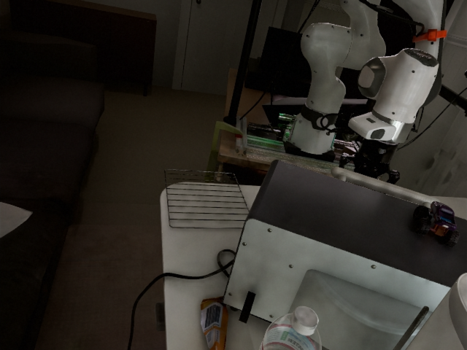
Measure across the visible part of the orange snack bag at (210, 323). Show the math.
Physical size ≈ 4.2 cm
Edges: (200, 323), (227, 323)
Apparent size = 227 - 200 = 27 px
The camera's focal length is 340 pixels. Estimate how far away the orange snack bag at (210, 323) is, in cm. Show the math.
Distance from the camera = focal length × physical size / apparent size = 340 × 4.2 / 27 = 52.9 cm
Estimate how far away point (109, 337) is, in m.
1.252
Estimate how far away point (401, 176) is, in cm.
224.4
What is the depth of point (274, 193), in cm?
52.5
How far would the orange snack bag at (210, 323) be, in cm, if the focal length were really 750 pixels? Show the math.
Distance from the camera = focal length × physical size / apparent size = 750 × 4.2 / 27 = 116.7 cm
